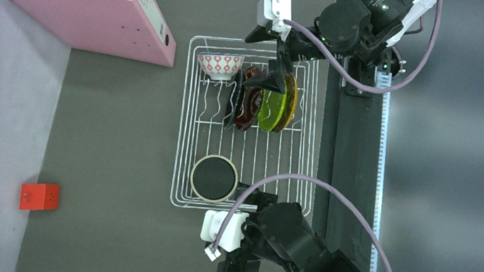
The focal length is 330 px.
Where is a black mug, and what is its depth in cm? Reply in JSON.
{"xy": [220, 178], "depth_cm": 71.4}
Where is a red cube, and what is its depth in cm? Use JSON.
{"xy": [29, 195], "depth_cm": 78.8}
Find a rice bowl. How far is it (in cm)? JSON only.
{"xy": [209, 64], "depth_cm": 78.2}
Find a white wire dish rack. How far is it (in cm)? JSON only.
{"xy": [191, 39], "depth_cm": 79.4}
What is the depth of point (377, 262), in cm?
83.2
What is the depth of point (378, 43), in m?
0.515
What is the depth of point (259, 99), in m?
0.729
